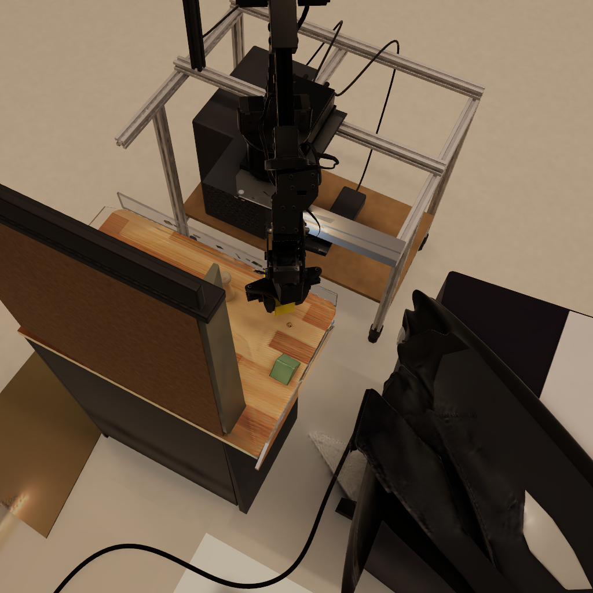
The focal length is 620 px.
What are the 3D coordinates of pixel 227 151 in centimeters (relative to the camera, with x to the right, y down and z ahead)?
(-11.5, -24.4, 103.9)

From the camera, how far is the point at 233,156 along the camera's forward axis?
40.71 inches

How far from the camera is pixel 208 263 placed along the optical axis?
3.135ft

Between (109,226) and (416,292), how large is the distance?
498 millimetres

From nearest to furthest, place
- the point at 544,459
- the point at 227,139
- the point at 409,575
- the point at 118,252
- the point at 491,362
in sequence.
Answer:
the point at 118,252 < the point at 544,459 < the point at 491,362 < the point at 409,575 < the point at 227,139

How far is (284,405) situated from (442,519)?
25.0cm

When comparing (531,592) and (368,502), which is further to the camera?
(368,502)

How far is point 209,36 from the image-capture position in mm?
1229

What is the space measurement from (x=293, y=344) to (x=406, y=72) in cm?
62.0

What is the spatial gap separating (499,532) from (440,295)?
393mm

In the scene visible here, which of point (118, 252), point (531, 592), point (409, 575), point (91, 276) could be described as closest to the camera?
point (118, 252)

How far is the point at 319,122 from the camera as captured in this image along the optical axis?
101.7cm

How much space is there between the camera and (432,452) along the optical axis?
31.93 inches

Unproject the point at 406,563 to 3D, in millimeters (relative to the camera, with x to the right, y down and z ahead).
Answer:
(182, 441, 1021)

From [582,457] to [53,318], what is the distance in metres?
0.727

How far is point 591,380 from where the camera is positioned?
0.939 metres

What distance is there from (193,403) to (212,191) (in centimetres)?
69.8

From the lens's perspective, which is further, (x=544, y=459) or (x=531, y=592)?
(x=544, y=459)

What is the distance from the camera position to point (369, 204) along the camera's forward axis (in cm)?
148.4

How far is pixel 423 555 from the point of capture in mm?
800

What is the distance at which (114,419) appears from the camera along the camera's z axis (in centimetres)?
111.7

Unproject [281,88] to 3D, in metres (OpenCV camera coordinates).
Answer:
(-0.017, -0.226, 0.670)

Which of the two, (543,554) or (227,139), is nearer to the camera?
(543,554)
